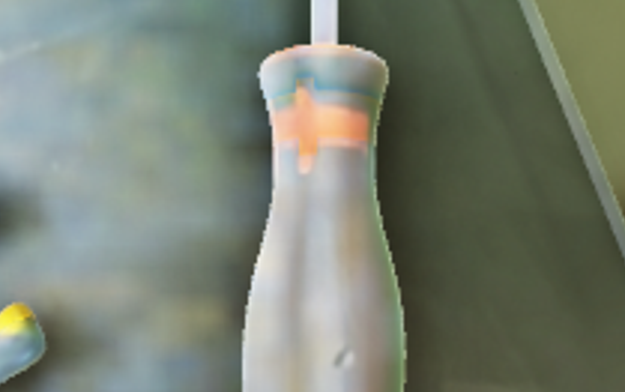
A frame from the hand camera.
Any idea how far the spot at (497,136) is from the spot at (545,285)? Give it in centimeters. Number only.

4.0

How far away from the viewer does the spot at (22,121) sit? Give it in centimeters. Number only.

24.3

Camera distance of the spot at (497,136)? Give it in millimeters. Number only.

244

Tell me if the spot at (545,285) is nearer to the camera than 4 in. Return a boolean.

false

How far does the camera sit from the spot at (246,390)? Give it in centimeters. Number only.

21.2

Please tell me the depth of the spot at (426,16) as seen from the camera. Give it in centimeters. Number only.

24.7

